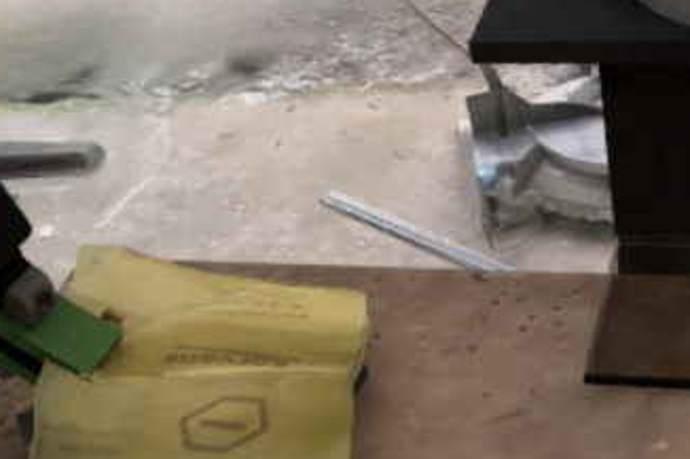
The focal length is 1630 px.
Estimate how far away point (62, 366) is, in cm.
56.0
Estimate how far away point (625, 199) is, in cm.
87.6
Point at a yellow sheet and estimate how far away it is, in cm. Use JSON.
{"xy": [210, 405], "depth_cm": 54.9}
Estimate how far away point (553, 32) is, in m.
0.788
